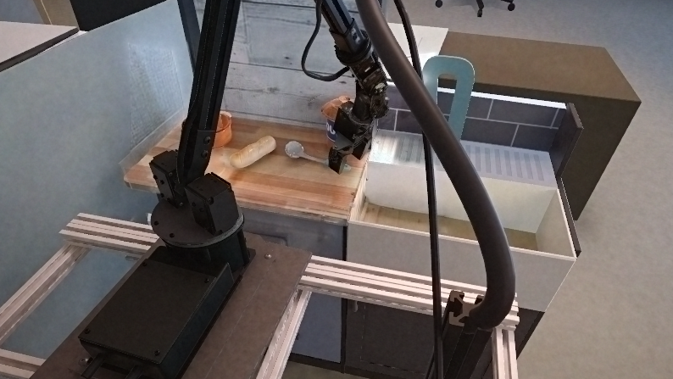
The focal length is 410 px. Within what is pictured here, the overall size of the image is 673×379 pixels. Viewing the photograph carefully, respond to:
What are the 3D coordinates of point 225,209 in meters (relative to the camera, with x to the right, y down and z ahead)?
(-0.106, 0.019, 0.397)

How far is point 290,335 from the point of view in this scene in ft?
1.445

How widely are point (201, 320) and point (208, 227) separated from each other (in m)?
0.090

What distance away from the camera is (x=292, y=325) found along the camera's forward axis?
1.477 ft

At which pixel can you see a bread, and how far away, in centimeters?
(264, 146), 75.2 centimeters

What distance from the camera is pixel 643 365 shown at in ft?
3.261

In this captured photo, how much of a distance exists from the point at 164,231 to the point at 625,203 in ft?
5.427

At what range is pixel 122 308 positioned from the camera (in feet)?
1.253

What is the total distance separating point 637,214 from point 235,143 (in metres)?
1.454

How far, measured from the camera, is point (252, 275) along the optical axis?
1.529ft

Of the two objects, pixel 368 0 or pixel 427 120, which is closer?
pixel 427 120

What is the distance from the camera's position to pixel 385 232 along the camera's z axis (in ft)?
2.046

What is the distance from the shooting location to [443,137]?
0.591 ft

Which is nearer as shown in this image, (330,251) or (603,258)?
(330,251)

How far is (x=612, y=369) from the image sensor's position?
3.235ft

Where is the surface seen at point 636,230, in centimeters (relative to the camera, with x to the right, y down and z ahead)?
(105.0, 14.2, 137.5)

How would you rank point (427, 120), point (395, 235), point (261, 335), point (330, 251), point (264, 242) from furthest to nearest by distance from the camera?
point (330, 251), point (395, 235), point (264, 242), point (261, 335), point (427, 120)

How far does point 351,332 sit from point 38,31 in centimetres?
79.8
